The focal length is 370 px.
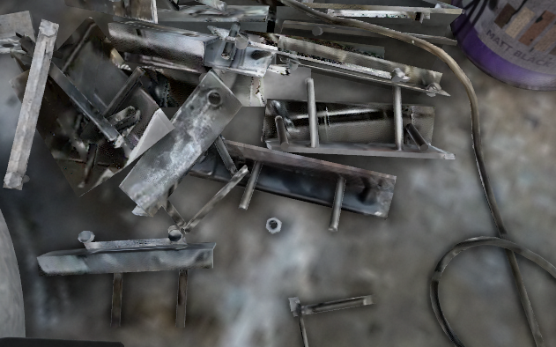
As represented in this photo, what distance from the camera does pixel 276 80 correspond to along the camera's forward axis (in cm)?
36.6

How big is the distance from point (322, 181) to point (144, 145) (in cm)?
16.7

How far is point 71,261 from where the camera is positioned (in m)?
0.32

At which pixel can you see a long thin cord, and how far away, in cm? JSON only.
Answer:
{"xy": [477, 150], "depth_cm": 37.0}

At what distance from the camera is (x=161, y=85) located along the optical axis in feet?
1.21

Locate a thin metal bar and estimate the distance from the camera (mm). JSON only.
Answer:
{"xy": [325, 307], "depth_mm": 322}

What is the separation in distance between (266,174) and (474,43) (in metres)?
0.25

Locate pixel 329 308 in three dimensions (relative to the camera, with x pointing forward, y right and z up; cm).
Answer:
(32.3, 4.4, -11.7)

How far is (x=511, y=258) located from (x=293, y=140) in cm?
22.3

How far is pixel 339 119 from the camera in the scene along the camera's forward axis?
37.6 cm

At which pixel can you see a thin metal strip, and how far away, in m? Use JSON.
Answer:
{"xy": [36, 84], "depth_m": 0.316}

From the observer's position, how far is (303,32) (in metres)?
0.39

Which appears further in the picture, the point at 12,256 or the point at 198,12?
the point at 198,12

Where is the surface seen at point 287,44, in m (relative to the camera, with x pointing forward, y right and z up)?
(0.354, 0.009, 0.120)

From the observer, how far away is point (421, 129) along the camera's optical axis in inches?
14.73

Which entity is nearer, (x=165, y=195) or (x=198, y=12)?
(x=165, y=195)

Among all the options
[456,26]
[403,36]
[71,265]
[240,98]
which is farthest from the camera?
[456,26]

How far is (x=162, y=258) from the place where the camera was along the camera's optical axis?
0.32 m

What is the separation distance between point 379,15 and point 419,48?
60 mm

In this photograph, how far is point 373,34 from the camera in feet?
1.16

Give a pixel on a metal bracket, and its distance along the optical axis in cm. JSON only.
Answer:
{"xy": [96, 126], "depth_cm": 30.1}
